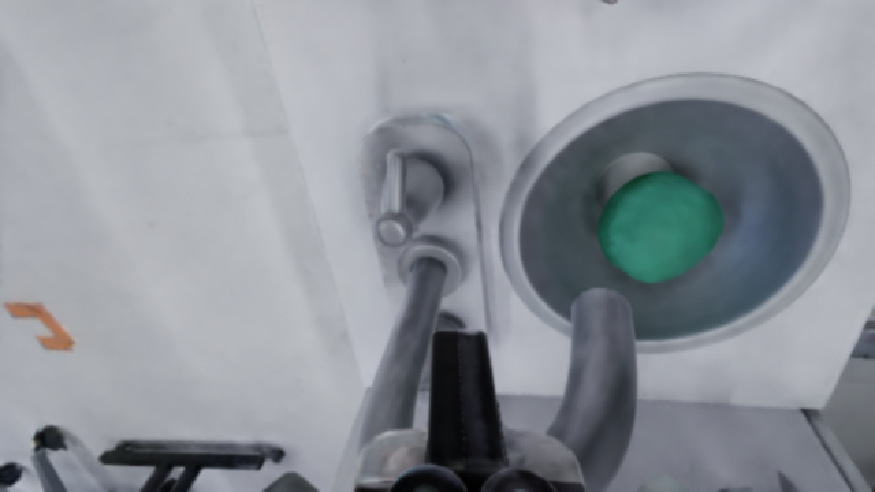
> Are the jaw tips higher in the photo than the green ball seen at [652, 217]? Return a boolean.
false
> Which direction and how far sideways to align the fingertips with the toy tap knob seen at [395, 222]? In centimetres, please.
left: 2.2 centimetres
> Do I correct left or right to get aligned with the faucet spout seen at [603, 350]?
right
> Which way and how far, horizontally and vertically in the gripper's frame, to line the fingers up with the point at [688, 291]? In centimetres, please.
right: 15.2 centimetres, down: 7.7 centimetres
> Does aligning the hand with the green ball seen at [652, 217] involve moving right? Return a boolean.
true
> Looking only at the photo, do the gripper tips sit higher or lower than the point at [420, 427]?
higher
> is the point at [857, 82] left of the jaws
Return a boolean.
false
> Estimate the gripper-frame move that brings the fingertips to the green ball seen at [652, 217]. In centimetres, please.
right: 10.9 centimetres, down: 1.9 centimetres, forward: 13.7 centimetres
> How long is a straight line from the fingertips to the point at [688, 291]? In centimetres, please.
approx. 23.1 centimetres
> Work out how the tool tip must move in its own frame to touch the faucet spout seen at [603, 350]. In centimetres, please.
right: 4.2 centimetres, down: 1.1 centimetres, forward: 1.8 centimetres
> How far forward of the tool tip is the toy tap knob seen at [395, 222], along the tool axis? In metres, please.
approx. 0.080 metres
